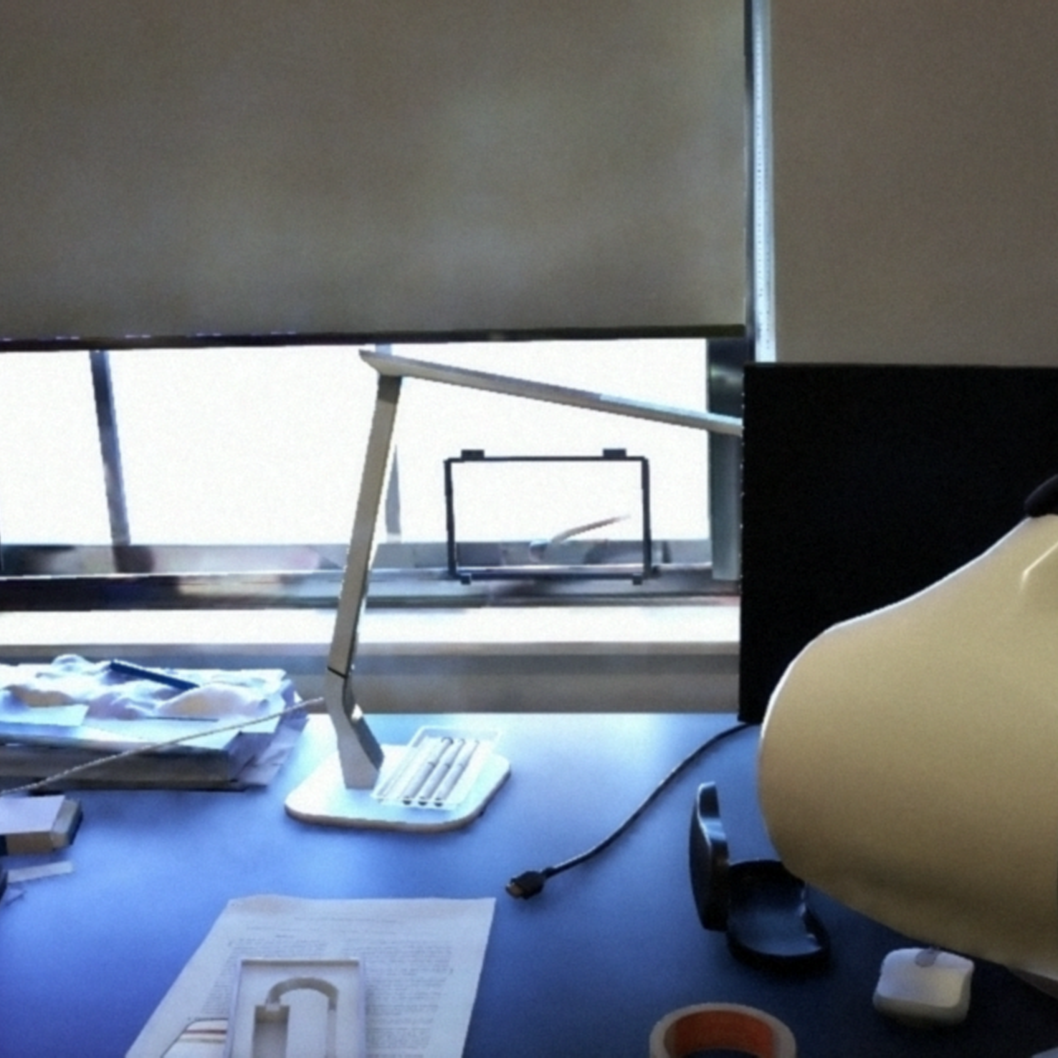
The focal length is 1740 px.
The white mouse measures six centimetres across.
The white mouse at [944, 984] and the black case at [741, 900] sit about twenty-two centimetres from each other.
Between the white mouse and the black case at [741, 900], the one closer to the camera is the white mouse.
